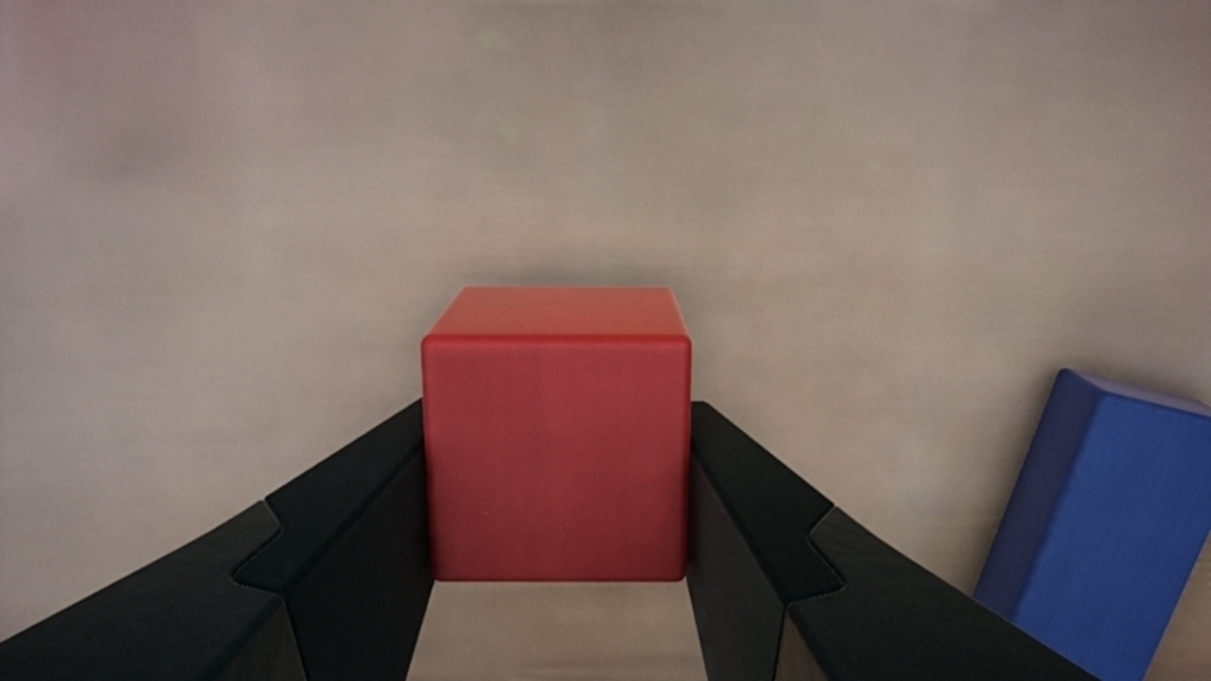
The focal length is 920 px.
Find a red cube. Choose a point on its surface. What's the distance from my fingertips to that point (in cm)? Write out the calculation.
Where the fingertips would meet: pixel (564, 416), depth ≈ 12.4 cm
Red cube: pixel (529, 384), depth ≈ 10.2 cm
Ahead = object depth - fingertip depth = 10.2 - 12.4 = -2.2 cm
Right of the fingertips ≈ -0.3 cm
Down from the fingertips ≈ -0.5 cm
Distance = √(ahead² + right² + down²) = √((-2.2)² + (-0.3)² + (-0.5)²) = 2.3 cm
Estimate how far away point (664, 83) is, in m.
0.14
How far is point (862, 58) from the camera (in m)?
0.14
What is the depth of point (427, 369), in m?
0.10
